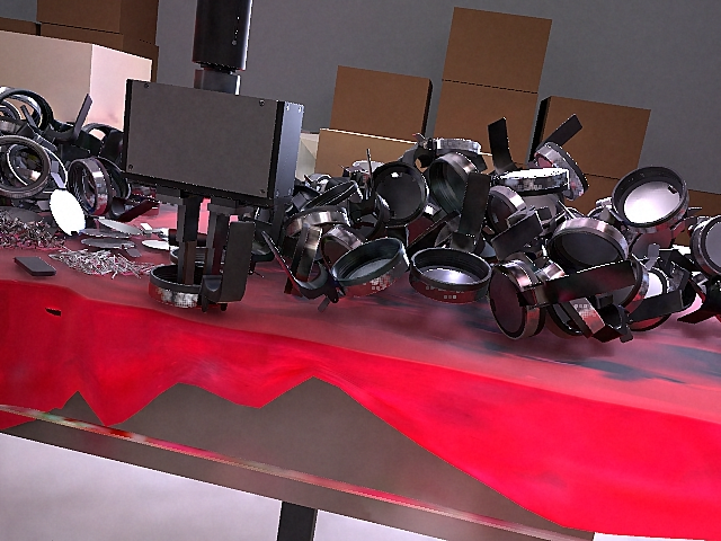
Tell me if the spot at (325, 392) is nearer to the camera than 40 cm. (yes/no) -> No.
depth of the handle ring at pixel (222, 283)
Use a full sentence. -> Seen from the camera, the handle ring at pixel (222, 283) lies at a depth of 51.7 cm.
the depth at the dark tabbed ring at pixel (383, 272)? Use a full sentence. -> Looking through the camera, the dark tabbed ring at pixel (383, 272) is about 57.1 cm away.
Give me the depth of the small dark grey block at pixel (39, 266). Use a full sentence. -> From where the picture was taken, the small dark grey block at pixel (39, 266) is about 58.8 cm away.
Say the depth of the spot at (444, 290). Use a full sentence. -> In camera coordinates, the spot at (444, 290) has a depth of 55.5 cm.
